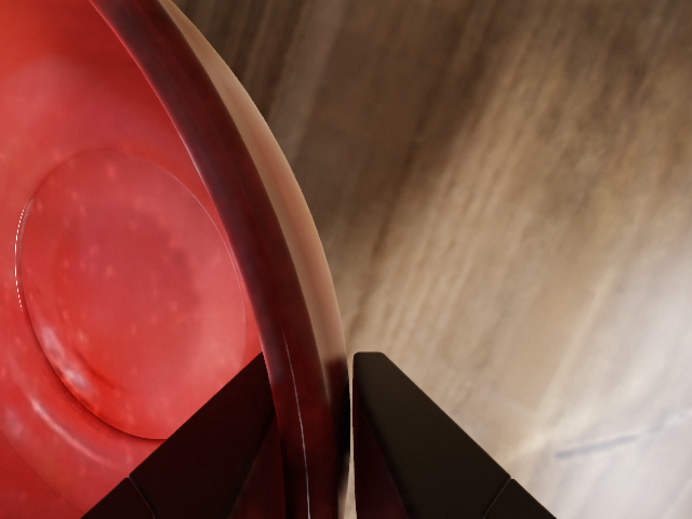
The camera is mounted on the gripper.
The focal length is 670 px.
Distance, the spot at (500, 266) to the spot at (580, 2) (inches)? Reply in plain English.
Straight-line distance, the spot at (500, 266) to the spot at (580, 2): 2.7 in.
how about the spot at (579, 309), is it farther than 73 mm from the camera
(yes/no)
yes
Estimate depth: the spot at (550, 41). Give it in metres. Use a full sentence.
From where the picture was taken, the spot at (550, 41) is about 0.165 m away.
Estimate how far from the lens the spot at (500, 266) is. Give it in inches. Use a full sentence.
The estimated depth of the spot at (500, 266) from the camera is 7.2 in.
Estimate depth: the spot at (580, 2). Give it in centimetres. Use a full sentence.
Looking through the camera, the spot at (580, 2) is about 16.1 cm away.
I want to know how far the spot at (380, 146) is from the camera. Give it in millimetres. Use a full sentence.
Measured from the camera, the spot at (380, 146) is 189 mm away.
